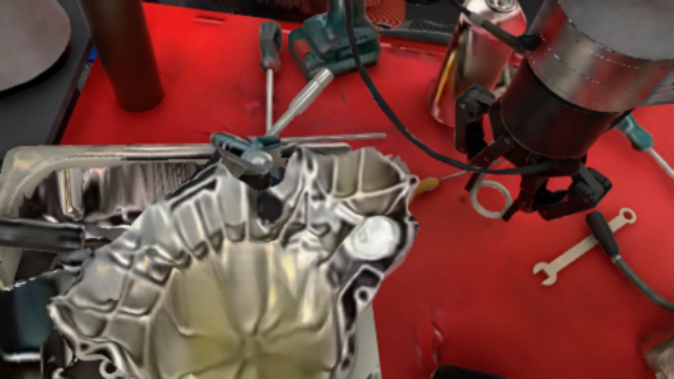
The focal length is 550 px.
Is the green handled screwdriver at pixel <641, 136> nearer the camera than the off-white ring at pixel <483, 184> is?
Answer: nope
As seen in the photo, which lies farther from the camera: the silver engine side cover at pixel <188, 280> or the combination wrench at pixel <566, 259>? Reply in plain English.
Answer: The combination wrench is the farther one.
From this vantage point, how far off is the spot at <265, 367>? Reply in plain English.
Answer: I'd estimate 423 mm.
The brown aerosol at pixel <123, 67> — depth? Reply in plain English.
Answer: It's roughly 545 mm from the lens.
From the camera, how far is the curved grey tube at pixel <594, 224>? Reply in plain English.
Answer: The depth is 571 mm.
Depth of the spot at <583, 140> from the viewer? Reply in plain English.
Answer: Estimated at 374 mm.
Tell me the distance between the camera and the spot at <315, 294>. Reply in plain English.
Answer: 444 mm.
